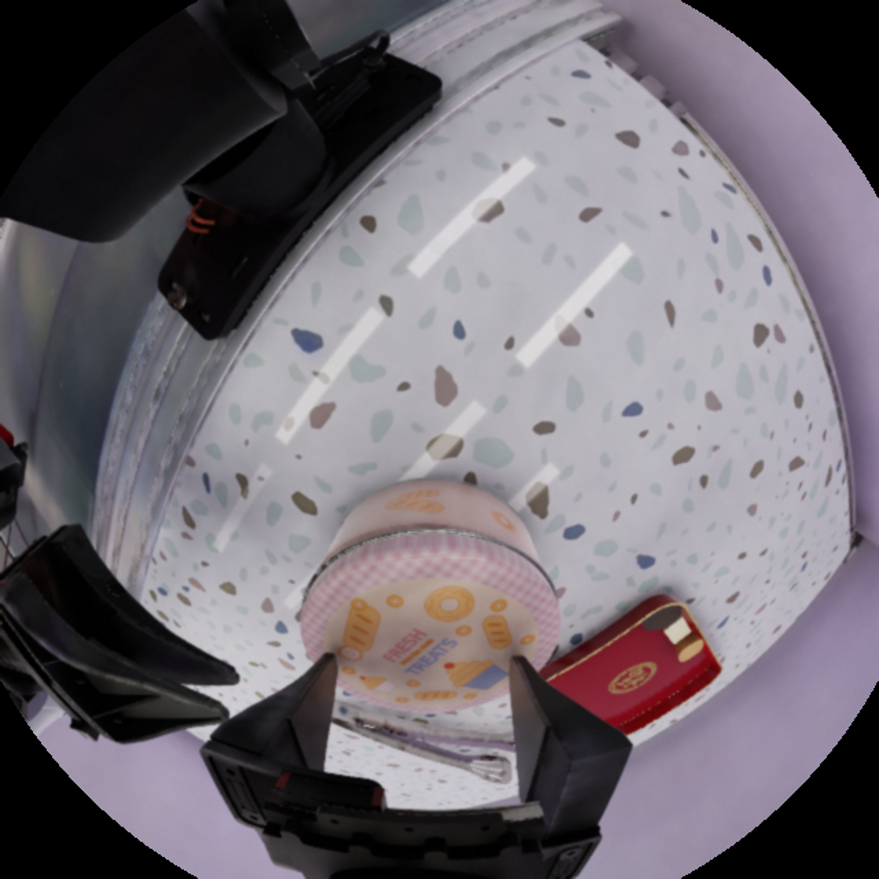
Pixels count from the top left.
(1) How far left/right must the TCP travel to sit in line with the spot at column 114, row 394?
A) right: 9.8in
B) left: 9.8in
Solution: B) left: 9.8in
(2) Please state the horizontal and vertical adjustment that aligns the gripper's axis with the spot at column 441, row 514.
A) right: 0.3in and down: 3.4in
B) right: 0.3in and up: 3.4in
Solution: B) right: 0.3in and up: 3.4in
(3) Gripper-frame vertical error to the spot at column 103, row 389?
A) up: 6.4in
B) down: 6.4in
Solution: A) up: 6.4in
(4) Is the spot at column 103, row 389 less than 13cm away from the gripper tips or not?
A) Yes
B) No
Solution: B) No
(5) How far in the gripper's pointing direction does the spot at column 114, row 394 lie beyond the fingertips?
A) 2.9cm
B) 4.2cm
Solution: A) 2.9cm
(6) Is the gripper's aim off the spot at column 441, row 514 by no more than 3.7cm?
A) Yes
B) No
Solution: B) No
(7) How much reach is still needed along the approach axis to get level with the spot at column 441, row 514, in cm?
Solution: 1.0cm
